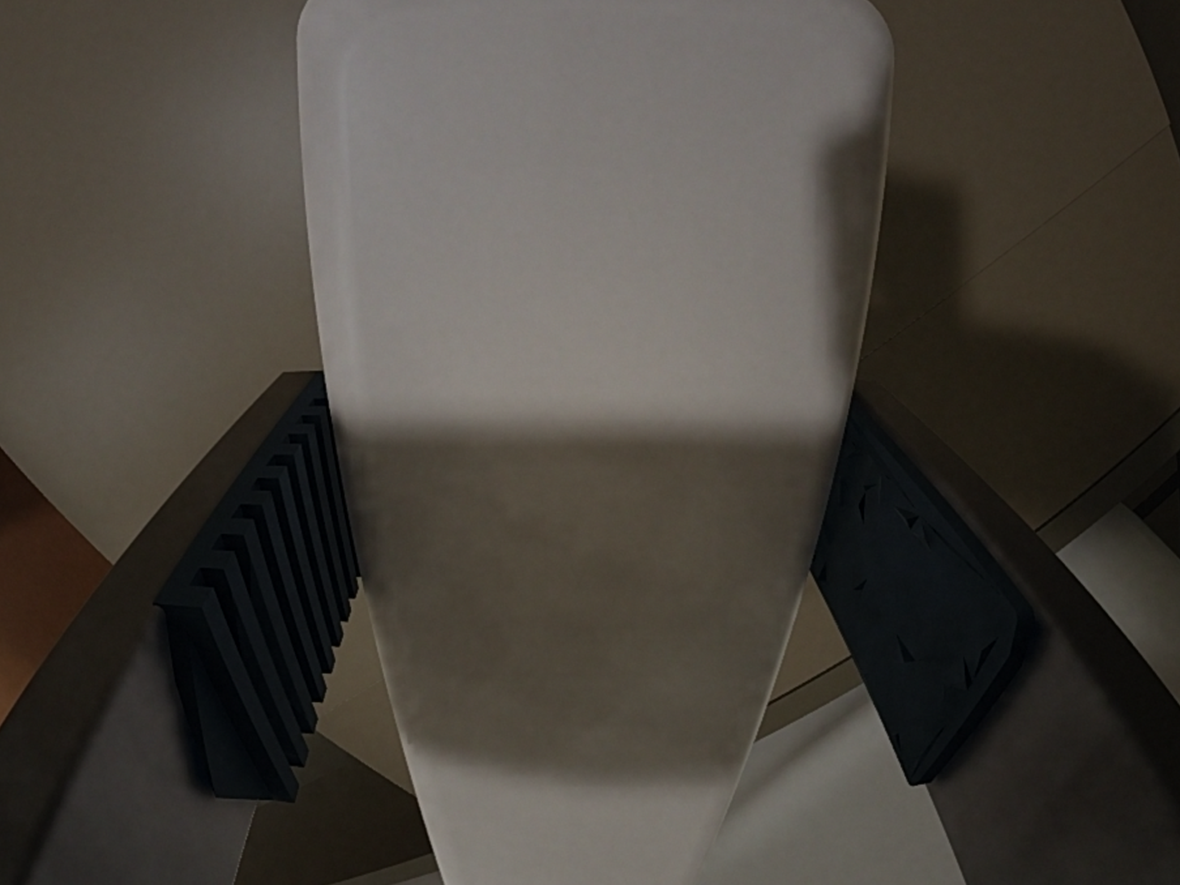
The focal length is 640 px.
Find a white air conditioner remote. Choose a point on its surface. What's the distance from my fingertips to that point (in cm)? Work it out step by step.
Where the fingertips would meet: pixel (586, 461), depth ~ 7.8 cm
White air conditioner remote: pixel (584, 383), depth ~ 5.6 cm
Forward = object depth - fingertip depth = 5.6 - 7.8 = -2.2 cm
Right of the fingertips ~ -0.1 cm
Down from the fingertips ~ -0.6 cm
Straight-line distance = sqrt(forward**2 + right**2 + down**2) = sqrt((-2.2)**2 + (-0.1)**2 + (-0.6)**2) = 2.3 cm
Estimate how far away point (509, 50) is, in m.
0.042
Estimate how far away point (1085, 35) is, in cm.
10.6
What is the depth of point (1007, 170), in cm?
12.9
